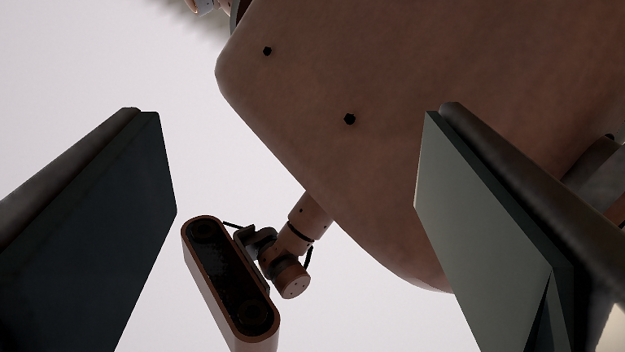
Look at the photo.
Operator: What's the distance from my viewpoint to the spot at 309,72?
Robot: approximately 0.300 m
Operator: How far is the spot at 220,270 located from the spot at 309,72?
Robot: approximately 0.198 m
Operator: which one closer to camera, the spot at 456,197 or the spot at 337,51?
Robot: the spot at 456,197
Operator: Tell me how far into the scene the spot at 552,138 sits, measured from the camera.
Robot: approximately 0.221 m
